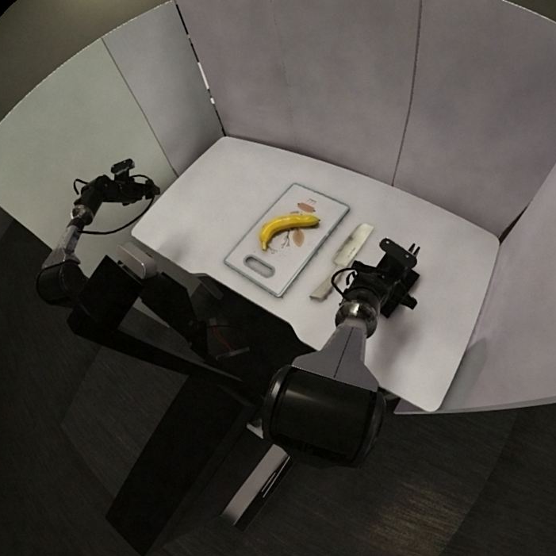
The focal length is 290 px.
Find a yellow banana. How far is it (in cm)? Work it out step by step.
Position in the image: (310, 219)
Edge pixels: (260, 239), (307, 214)
Apparent span = √((307 − 260)² + (239 − 214)²) = 53 px
True span ≈ 15.4 cm
Depth = focal length × true span ÷ apparent span = 290 × 15.4 ÷ 53 = 84.3 cm
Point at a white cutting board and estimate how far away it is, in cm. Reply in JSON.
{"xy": [281, 254], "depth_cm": 81.6}
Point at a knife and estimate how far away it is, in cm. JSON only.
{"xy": [354, 239], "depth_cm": 81.5}
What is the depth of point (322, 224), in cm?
83.8
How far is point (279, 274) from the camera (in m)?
0.793
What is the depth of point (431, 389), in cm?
64.2
